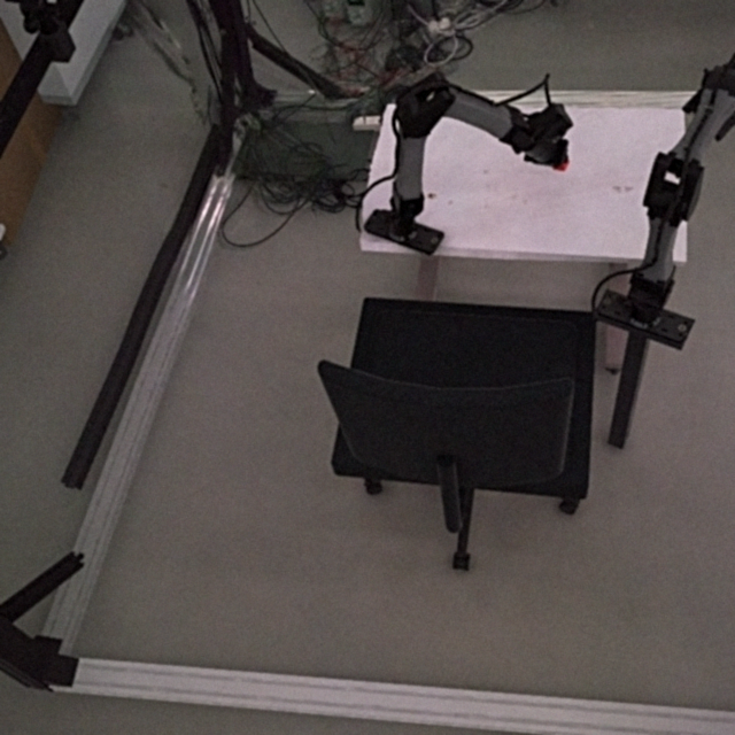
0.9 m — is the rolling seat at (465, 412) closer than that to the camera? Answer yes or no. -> No.
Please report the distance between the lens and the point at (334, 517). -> 2.68 m.
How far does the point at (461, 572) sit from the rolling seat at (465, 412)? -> 0.97 m.
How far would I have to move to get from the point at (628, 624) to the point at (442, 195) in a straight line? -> 1.18 m.
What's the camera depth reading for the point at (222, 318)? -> 3.10 m.
